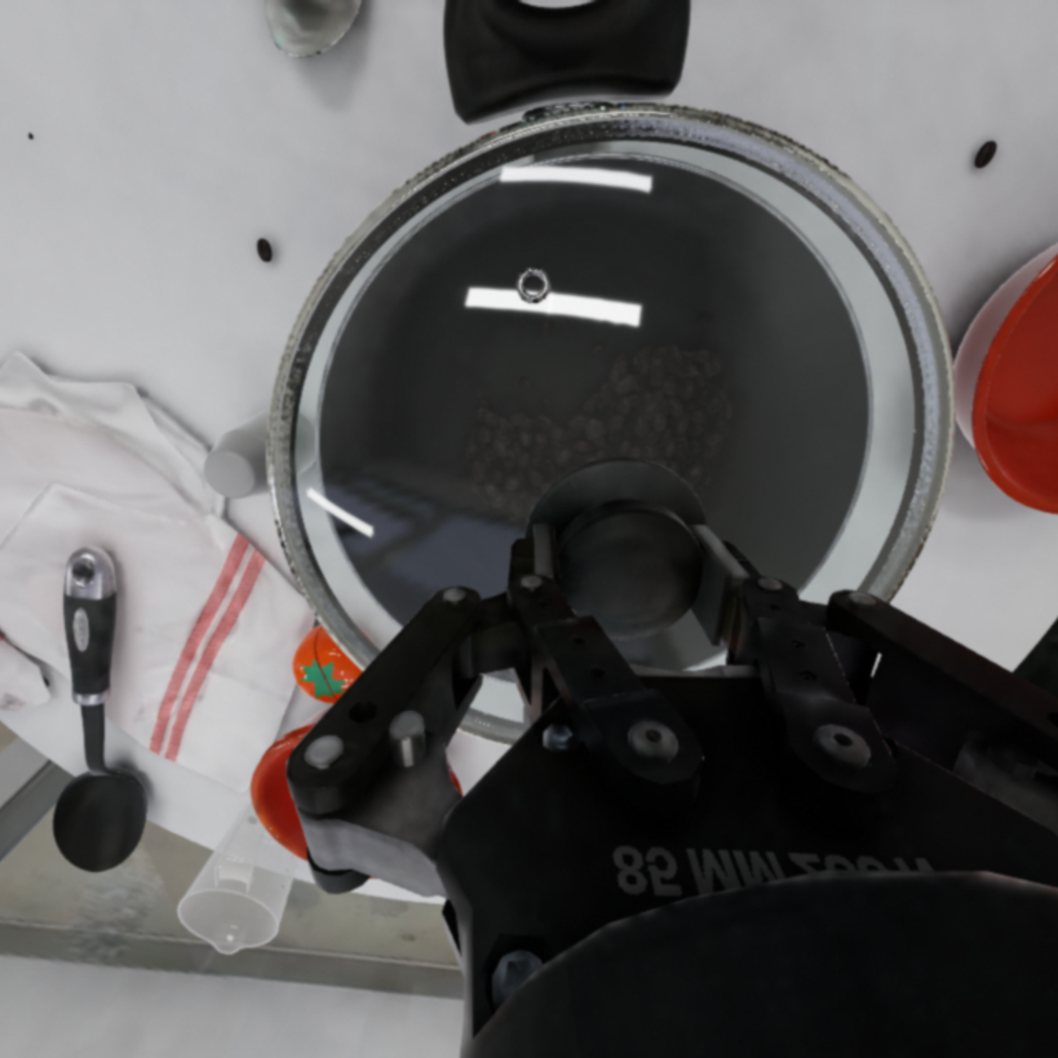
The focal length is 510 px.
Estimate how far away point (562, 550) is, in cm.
14.4
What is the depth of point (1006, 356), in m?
0.29
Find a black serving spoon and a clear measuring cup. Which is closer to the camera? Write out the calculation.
Black serving spoon: at (83, 814), depth ≈ 46.6 cm
Clear measuring cup: at (256, 880), depth ≈ 41.4 cm
Compare the depths: 41.4 < 46.6
Closer to the camera: clear measuring cup
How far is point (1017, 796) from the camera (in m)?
0.08
